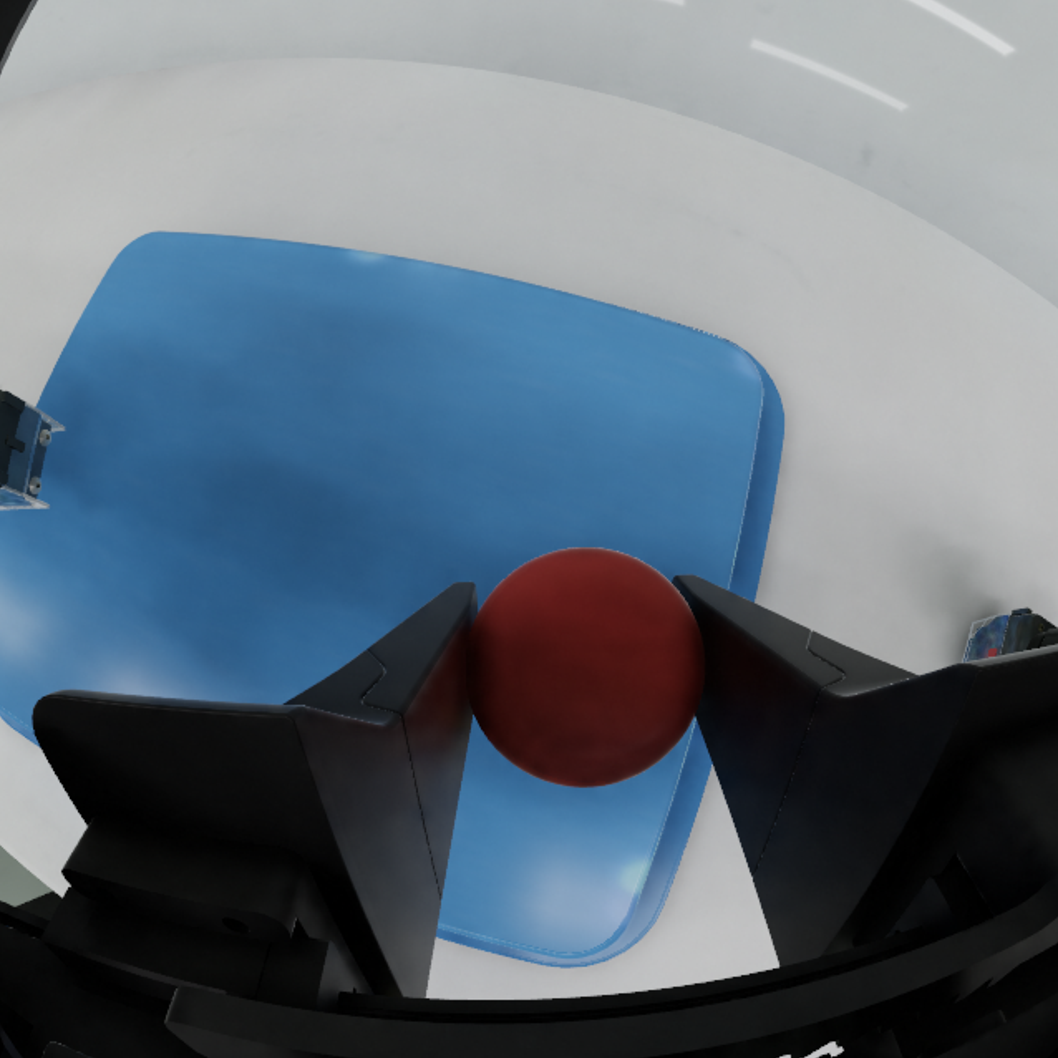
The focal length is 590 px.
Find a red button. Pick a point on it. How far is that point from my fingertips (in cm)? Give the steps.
Where the fingertips would meet: at (565, 605), depth ≈ 11.3 cm
Red button: at (604, 644), depth ≈ 8.8 cm
Forward = object depth - fingertip depth = 8.8 - 11.3 = -2.5 cm
Right of the fingertips ≈ 0.4 cm
Down from the fingertips ≈ 0.4 cm
Total distance = √(forward² + right² + down²) = √((-2.5)² + 0.4² + 0.4²) = 2.6 cm
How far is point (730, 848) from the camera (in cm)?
20.2
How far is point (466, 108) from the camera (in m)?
0.270
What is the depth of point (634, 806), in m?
0.172
